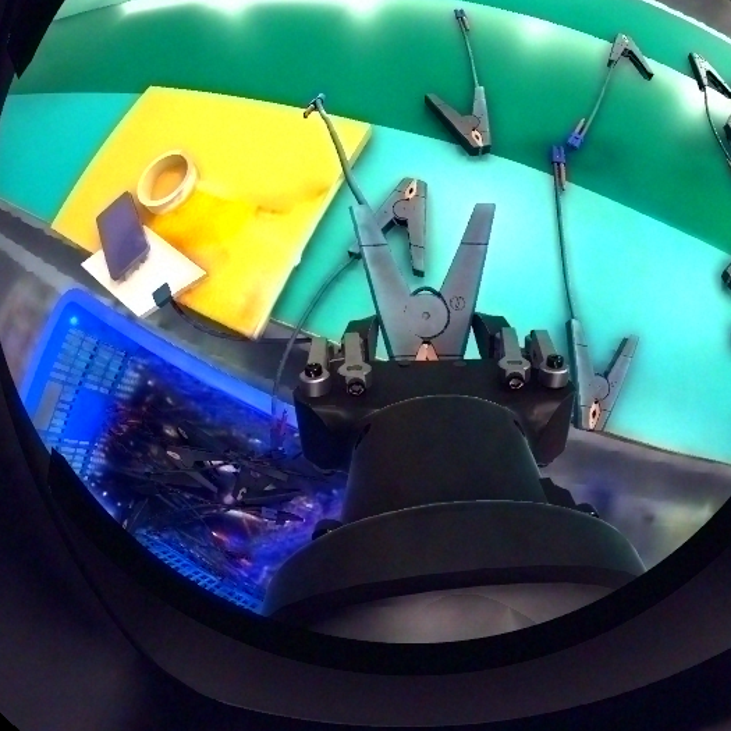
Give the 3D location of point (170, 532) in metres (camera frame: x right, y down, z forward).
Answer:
(-0.415, 0.365, 0.745)

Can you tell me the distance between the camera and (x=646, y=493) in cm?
100.7

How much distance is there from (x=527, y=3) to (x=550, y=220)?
534mm

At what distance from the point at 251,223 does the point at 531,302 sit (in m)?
0.339

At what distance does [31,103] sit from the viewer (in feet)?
2.141

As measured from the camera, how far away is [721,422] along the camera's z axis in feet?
1.163

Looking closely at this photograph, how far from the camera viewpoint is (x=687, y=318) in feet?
1.251

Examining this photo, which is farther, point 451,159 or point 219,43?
point 219,43

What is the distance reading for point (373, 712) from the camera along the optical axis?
15 mm

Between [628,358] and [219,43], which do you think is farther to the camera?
[219,43]

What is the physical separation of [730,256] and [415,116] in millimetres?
502

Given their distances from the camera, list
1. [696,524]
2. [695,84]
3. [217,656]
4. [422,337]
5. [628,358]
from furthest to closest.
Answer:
1. [696,524]
2. [695,84]
3. [628,358]
4. [422,337]
5. [217,656]

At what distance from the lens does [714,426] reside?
1.167 feet

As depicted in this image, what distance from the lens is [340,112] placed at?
49.0cm

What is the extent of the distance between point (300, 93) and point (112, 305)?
4.084 ft

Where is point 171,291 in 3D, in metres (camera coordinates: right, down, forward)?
(-0.231, -0.079, 0.435)

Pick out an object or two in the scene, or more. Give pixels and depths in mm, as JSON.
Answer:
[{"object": "cable clamp", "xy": [407, 202], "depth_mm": 429}, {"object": "blue plastic crate", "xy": [92, 411], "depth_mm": 695}]

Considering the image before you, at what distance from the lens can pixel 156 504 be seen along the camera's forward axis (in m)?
0.722
